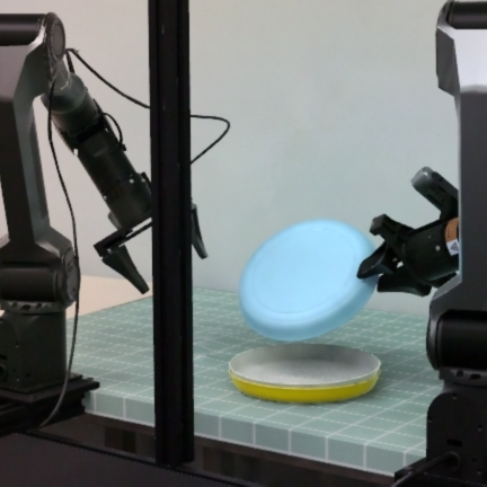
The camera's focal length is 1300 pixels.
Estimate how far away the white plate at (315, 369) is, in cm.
159.5
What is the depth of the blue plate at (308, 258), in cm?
156.0
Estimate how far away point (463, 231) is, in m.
1.172
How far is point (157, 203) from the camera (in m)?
1.336
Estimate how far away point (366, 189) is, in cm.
202.5
